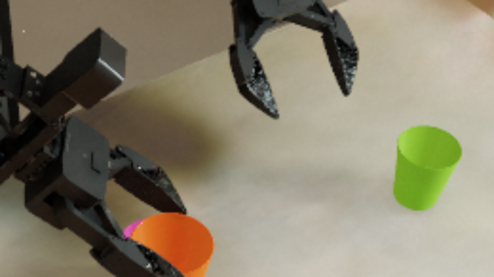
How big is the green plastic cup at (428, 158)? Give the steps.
Real size: about 10.2 cm
Opposite edges: (424, 210), (431, 127)
Size in the image = sqrt((431 - 424)^2 + (210 - 127)^2) = 83 px
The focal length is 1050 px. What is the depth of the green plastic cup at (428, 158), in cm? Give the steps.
Depth = focal length * real size / size in the image = 1050 * 10.2 / 83 = 129.0 cm
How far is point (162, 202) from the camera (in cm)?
99.6
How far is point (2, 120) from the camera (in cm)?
86.7
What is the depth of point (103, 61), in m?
0.80
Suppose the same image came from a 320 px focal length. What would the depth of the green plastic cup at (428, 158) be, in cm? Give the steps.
Depth = focal length * real size / size in the image = 320 * 10.2 / 83 = 39.3 cm
